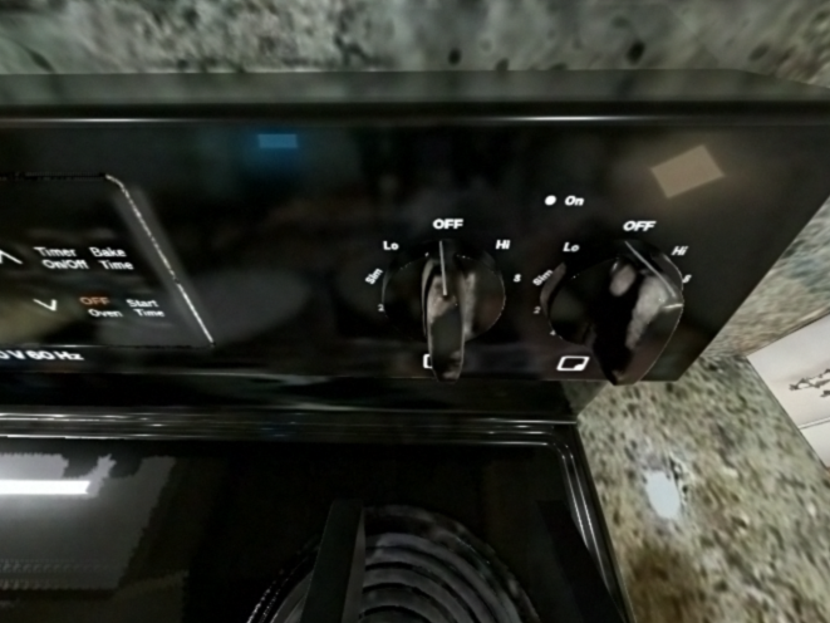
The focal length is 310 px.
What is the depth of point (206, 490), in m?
0.27
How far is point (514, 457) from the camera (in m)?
0.29
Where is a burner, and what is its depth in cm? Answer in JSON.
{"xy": [382, 543], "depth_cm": 23.4}
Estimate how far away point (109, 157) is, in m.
0.11
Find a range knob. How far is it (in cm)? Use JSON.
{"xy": [628, 284], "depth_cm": 10.9}
